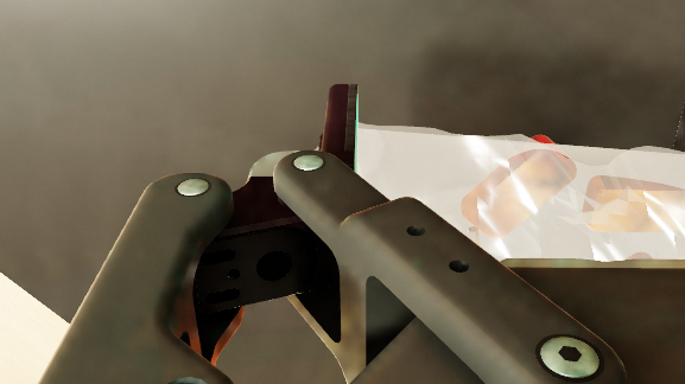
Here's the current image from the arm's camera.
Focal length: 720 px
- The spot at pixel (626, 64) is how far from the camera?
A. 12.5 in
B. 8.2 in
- B.
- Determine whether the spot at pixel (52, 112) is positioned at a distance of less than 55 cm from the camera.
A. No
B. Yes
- B.
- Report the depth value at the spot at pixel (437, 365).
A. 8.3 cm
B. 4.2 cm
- A.
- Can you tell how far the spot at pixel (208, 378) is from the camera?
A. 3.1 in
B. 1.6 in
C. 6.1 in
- A.
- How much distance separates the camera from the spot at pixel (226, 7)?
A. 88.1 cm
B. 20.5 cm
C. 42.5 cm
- B.
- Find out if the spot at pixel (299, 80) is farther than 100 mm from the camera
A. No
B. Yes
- B.
